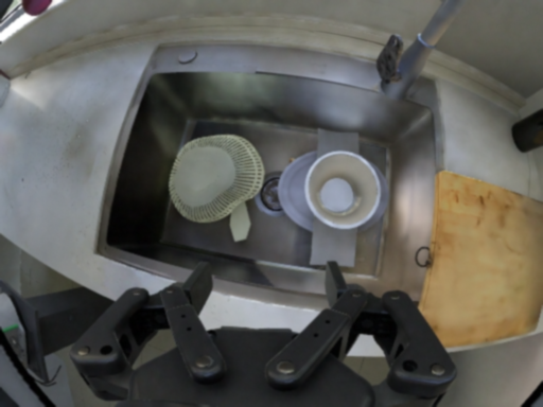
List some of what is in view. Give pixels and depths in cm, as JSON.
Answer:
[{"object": "pale yellow colander", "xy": [208, 173], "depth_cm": 46.1}, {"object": "grey tap", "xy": [407, 70], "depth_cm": 29.3}, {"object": "cream bowl", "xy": [350, 182], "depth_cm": 51.5}]

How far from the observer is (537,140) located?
26.8cm

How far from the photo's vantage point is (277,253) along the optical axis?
1.825 feet

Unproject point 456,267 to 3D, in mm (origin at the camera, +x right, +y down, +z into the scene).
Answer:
(296, 103, 299)

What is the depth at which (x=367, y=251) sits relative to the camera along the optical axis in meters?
0.544

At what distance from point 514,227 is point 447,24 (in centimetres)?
38.3

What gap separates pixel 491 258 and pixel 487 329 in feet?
0.453

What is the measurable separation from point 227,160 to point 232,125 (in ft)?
0.593

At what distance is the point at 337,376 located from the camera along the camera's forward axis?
6.2 cm

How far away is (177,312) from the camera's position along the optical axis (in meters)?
0.088

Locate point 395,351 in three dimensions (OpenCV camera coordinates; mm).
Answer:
(53, 63, 80)

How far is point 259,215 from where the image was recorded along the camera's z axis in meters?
0.570

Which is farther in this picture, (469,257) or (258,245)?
(258,245)

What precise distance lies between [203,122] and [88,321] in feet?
2.523

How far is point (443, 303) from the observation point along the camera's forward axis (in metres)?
0.293

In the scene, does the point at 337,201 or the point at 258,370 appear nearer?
the point at 258,370

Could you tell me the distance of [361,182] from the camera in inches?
19.61
